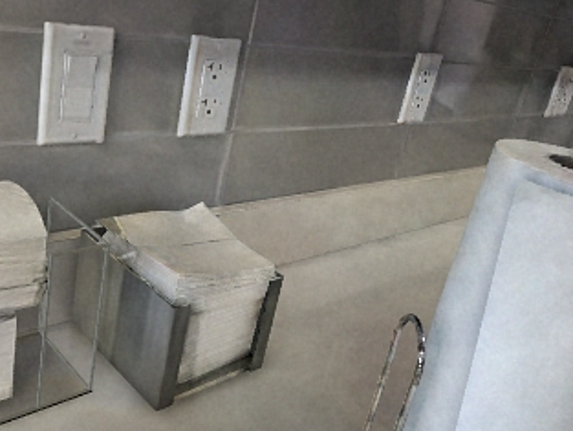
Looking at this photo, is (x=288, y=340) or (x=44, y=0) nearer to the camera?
(x=44, y=0)

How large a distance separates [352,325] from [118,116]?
1.284 feet

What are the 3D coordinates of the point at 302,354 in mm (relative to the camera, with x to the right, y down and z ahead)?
(18, 157, 707)

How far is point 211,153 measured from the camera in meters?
0.734

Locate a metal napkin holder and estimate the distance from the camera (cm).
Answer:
[145,360], 56.7 cm

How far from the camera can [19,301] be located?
1.581 ft

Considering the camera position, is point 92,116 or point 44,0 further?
point 92,116

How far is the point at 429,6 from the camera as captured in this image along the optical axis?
93.1cm

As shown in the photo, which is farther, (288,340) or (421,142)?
(421,142)

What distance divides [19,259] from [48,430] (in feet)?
0.514

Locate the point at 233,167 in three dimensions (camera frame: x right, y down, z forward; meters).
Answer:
(-0.067, -0.060, 0.771)

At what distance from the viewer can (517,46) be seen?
1189 millimetres

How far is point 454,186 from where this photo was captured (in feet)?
3.951

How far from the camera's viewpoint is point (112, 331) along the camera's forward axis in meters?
0.601

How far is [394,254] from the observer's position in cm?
103.7

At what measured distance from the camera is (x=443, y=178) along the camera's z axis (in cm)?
115.9

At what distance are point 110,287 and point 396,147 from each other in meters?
0.589

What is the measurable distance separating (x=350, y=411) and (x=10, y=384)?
32.8 centimetres
